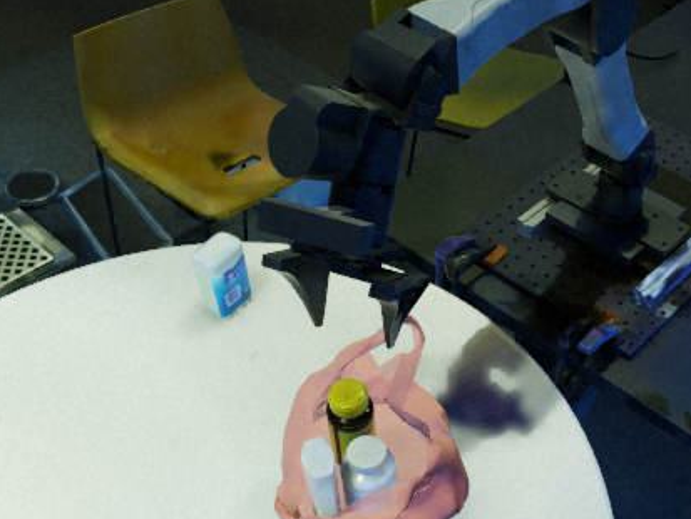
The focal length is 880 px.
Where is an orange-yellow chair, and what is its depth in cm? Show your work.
Pixel: (163, 66)
Endpoints: (95, 147), (282, 103)
Span in pixels = √((282 − 95)² + (147 − 103)²) = 192 px
Physical span ≈ 43.6 cm
Depth = focal length × physical span ÷ span in pixels = 880 × 43.6 ÷ 192 = 199.8 cm
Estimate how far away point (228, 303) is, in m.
1.100
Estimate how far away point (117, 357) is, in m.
1.070
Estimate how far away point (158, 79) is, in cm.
193.5
